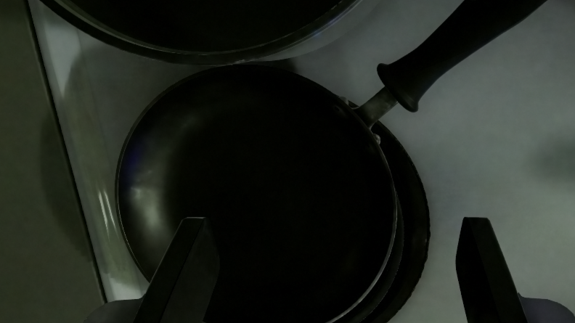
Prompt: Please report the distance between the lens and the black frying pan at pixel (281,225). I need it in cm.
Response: 34.4 cm.

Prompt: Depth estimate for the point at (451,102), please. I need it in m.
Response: 0.314 m.

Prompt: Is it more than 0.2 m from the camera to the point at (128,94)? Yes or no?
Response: Yes.

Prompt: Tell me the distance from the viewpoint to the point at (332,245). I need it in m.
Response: 0.339 m.

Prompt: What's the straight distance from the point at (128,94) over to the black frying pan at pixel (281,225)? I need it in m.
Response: 0.161 m.

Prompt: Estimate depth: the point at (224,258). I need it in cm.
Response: 36.2 cm.

